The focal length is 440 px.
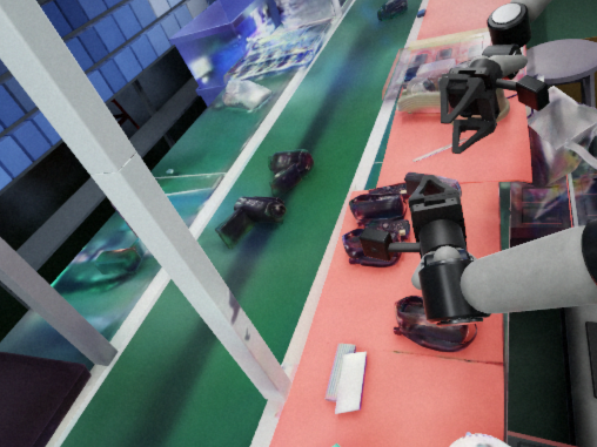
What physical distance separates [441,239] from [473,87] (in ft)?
0.83

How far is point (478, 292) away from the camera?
1.335 feet

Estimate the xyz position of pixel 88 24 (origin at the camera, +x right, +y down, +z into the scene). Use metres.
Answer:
(-0.975, -0.930, 2.025)

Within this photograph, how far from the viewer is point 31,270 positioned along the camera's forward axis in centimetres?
72.2

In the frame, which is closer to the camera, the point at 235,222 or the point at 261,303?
the point at 261,303

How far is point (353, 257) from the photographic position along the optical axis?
832 millimetres

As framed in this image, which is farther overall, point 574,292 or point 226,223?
point 226,223

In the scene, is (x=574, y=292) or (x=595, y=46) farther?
(x=595, y=46)

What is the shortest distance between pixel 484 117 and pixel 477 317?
0.41 m

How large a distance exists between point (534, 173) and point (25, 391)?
1.33m

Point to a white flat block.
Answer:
[354, 403]

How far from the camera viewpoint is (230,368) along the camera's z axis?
0.78 metres

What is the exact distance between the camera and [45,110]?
36.9cm

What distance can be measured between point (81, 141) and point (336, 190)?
729 mm

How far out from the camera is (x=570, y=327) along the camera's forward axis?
1139mm

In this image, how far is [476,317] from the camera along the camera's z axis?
43.0cm

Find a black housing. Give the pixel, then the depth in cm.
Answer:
(368, 205), 88.2 cm

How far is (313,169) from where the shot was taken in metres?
1.15

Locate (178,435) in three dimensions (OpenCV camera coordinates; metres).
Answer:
(-0.193, 0.341, 0.716)
